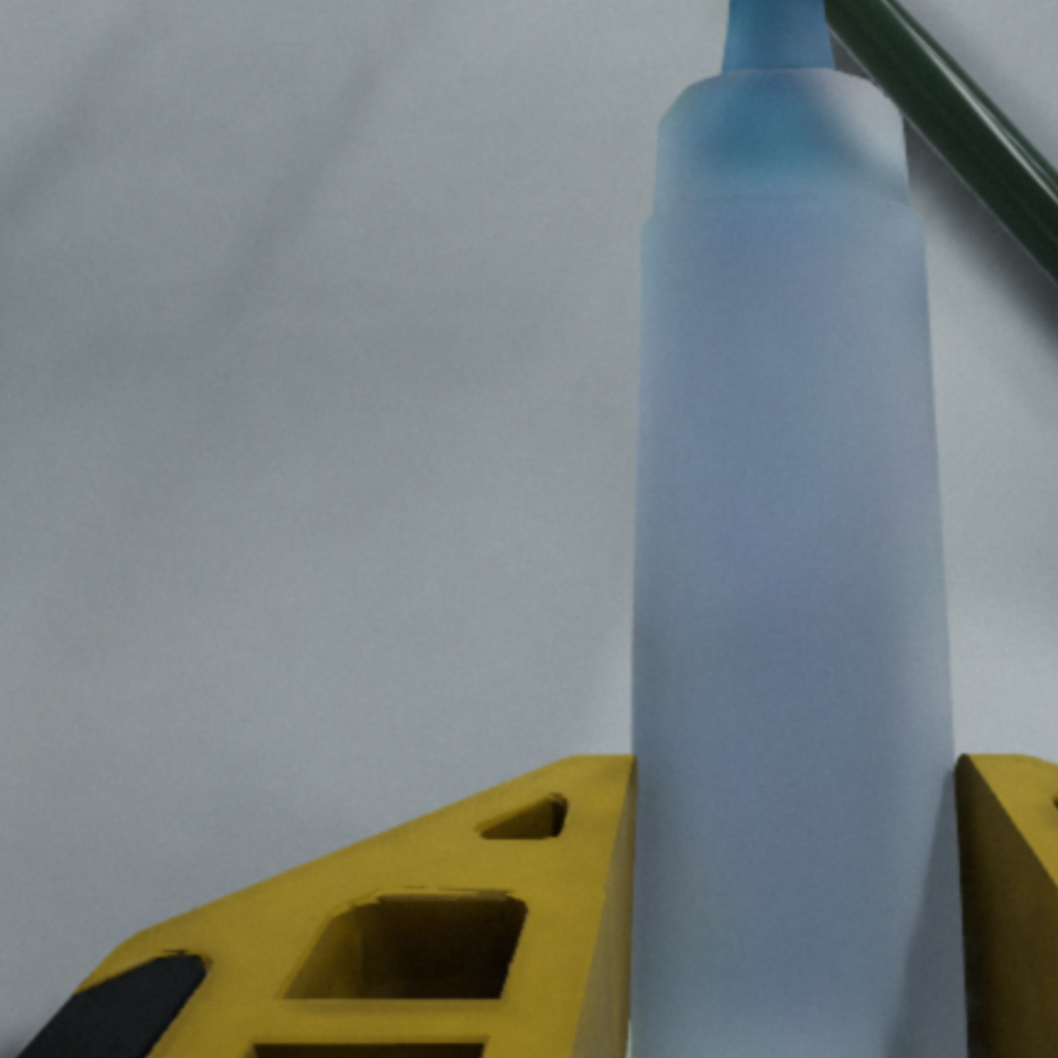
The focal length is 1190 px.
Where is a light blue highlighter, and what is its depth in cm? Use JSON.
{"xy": [779, 185], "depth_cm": 9.9}
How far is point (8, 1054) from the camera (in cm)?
16.8
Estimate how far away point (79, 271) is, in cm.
19.4
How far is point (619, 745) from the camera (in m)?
0.178
